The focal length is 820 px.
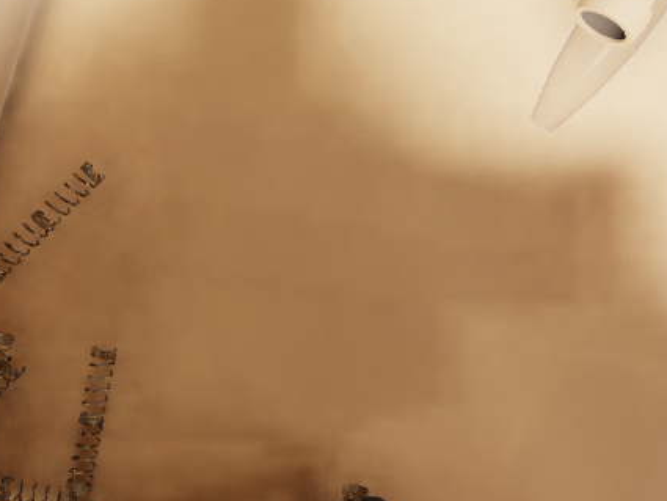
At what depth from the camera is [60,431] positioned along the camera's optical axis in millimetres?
133

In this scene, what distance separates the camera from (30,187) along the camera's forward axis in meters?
0.131

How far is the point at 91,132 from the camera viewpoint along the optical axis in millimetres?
130

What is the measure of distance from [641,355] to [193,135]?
3.18 inches

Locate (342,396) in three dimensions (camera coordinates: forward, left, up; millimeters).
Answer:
(133, -2, -24)

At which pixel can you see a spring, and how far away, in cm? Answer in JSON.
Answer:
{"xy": [5, 341], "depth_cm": 12.6}

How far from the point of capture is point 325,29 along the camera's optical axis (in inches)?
5.11

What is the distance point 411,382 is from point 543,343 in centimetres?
2.2

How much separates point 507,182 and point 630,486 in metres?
0.054

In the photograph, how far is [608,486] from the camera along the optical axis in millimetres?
134

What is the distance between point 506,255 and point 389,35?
1.57 inches

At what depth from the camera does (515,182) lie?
0.132m

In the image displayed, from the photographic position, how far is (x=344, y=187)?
13.1cm

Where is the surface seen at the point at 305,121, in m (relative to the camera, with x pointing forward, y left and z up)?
(0.130, 0.005, 0.021)

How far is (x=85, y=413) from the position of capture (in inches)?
5.20
